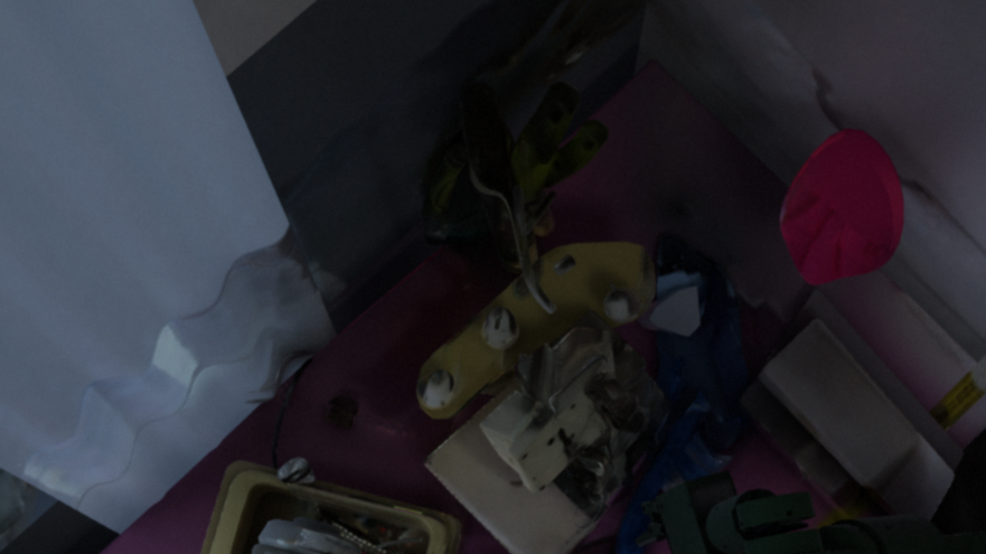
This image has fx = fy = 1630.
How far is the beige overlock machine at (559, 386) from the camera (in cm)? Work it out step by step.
Real size ~ 23.3 cm
Edge pixels: (441, 346), (664, 422)
Size in pixels = sqrt((664 - 441)**2 + (422 - 346)**2) = 236 px
Distance from the camera = focal length * real size / size in pixels = 1630 * 23.3 / 236 = 160.9 cm
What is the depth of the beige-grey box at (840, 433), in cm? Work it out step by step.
Real size ~ 13.7 cm
Edge pixels: (797, 472), (899, 380)
Size in pixels = sqrt((899 - 797)**2 + (472 - 380)**2) = 137 px
Distance from the camera = focal length * real size / size in pixels = 1630 * 13.7 / 137 = 163.0 cm
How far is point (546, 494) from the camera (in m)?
1.559
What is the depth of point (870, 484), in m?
1.566
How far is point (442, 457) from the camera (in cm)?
157.6
